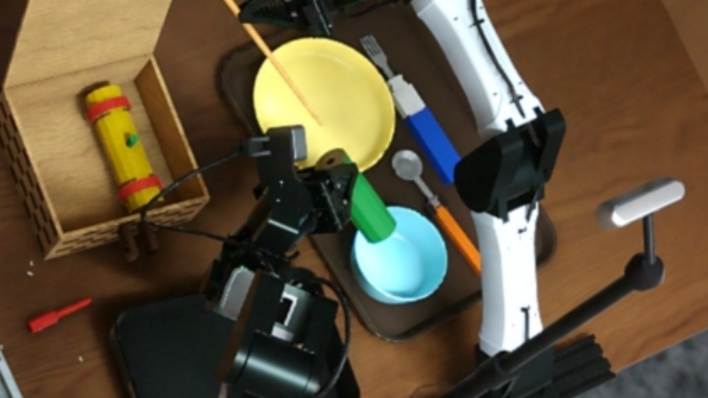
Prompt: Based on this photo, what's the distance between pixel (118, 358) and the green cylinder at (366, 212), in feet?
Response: 1.1

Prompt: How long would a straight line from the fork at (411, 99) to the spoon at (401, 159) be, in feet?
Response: 0.3

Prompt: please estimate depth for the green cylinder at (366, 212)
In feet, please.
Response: 11.5

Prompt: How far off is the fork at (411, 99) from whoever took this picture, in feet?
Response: 12.2

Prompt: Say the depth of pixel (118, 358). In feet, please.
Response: 11.3

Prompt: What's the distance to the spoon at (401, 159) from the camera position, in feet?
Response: 12.1

